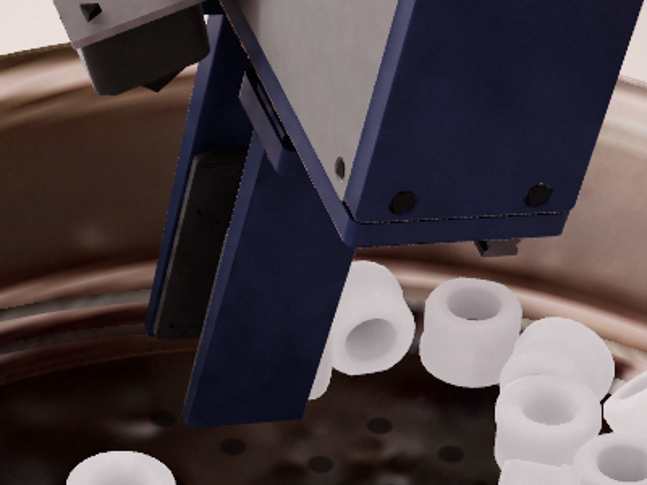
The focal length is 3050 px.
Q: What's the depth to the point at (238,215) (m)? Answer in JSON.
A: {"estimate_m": 0.614}
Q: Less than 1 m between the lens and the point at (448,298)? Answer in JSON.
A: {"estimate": true}
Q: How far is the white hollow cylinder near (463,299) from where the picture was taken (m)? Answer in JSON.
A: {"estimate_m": 0.722}
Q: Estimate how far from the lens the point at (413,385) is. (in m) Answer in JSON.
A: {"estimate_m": 0.717}
